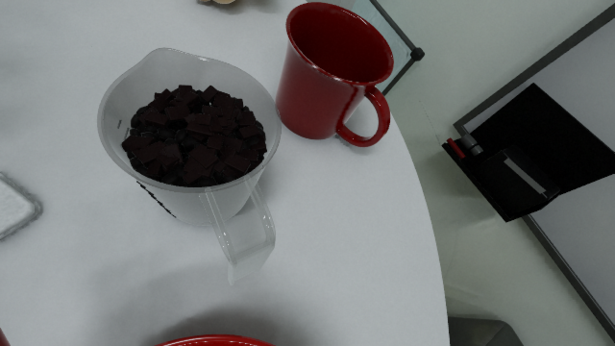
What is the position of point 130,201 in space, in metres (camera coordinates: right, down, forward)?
(-0.126, 0.020, 0.174)

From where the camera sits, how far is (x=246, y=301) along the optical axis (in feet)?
0.553

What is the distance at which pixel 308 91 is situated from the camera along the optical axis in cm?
19.3

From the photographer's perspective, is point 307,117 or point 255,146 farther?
point 307,117

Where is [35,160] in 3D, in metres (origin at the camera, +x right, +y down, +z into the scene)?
(-0.186, -0.009, 0.167)

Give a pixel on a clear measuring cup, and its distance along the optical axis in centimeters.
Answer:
[242, 246], 10.2 centimeters

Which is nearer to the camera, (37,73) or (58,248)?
(58,248)

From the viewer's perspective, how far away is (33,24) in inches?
8.28

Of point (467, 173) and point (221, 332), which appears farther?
point (467, 173)

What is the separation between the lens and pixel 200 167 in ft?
0.403

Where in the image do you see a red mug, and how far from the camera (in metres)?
(325, 36), 0.228 metres

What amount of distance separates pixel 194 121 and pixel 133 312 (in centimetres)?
12.2

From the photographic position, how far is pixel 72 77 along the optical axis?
200 mm

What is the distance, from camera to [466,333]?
688 mm

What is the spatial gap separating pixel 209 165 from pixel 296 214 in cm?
10.1

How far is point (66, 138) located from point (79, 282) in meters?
0.103

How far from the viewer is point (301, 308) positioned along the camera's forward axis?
177 millimetres

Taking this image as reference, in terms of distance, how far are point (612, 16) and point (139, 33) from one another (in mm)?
669

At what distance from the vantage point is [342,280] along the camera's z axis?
195 millimetres

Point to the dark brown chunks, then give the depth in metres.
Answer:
(234,161), 0.129 metres
